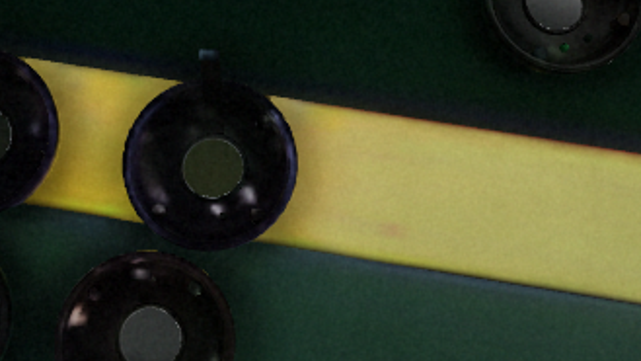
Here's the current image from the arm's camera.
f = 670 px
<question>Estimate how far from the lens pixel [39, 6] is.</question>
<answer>18.1 centimetres</answer>
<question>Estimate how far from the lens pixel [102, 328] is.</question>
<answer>16.4 centimetres</answer>
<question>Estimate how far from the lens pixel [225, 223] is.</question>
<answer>16.8 centimetres</answer>
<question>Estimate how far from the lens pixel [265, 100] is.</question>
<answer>16.7 centimetres</answer>
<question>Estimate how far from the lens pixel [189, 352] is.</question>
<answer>16.4 centimetres</answer>
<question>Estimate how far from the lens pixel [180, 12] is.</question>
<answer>18.3 centimetres</answer>
